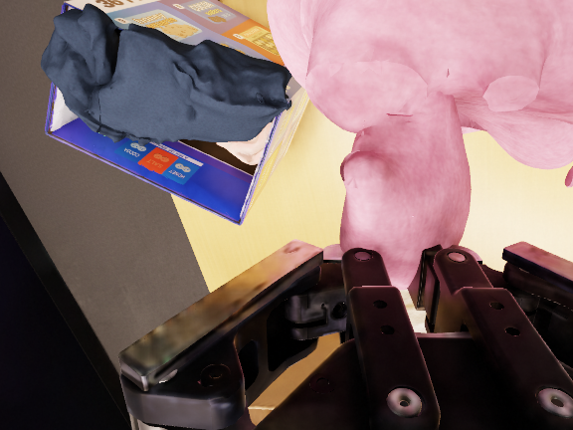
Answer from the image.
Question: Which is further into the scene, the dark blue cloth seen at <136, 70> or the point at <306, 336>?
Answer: the dark blue cloth seen at <136, 70>

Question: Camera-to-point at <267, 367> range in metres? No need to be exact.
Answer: 0.12 m

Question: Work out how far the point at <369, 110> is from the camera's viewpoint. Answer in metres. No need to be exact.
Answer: 0.13 m

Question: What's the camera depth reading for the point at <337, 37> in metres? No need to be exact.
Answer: 0.13 m

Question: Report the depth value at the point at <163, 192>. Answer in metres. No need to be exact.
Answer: 1.82 m

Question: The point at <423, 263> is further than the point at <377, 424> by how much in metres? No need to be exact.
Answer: 0.06 m

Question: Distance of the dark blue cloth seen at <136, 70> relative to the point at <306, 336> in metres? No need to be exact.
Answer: 0.33 m

